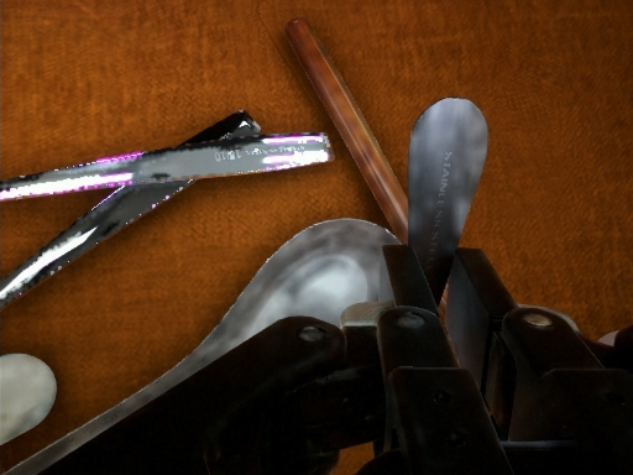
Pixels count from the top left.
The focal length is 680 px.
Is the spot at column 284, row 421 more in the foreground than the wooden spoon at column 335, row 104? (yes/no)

Yes

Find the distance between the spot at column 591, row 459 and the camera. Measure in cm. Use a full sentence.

In this image, the depth of the spot at column 591, row 459 is roughly 8.7 cm.

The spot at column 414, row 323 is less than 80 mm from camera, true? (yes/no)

No

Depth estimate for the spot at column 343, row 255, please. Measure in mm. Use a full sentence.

In this image, the depth of the spot at column 343, row 255 is roughly 236 mm.

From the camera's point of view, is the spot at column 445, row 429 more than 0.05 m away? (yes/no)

Yes

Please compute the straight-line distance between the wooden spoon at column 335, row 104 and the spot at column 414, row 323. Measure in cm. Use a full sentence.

Measured in 3D, the distance from the wooden spoon at column 335, row 104 to the spot at column 414, row 323 is 14.9 cm.

